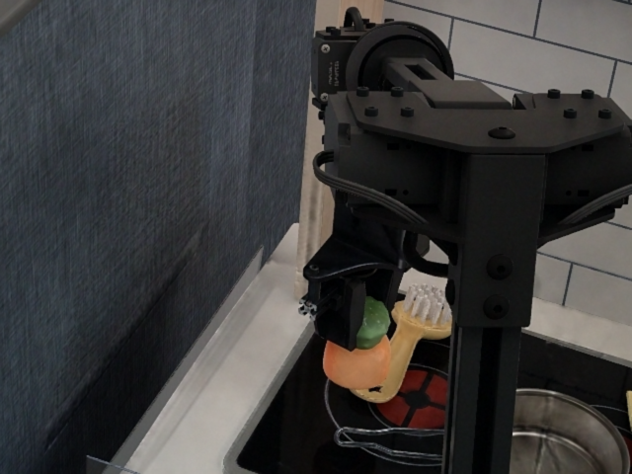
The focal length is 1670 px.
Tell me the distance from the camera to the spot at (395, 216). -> 559 mm
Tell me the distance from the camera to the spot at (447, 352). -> 1025 mm
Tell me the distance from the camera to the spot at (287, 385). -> 991 mm
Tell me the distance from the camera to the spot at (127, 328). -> 1114 mm
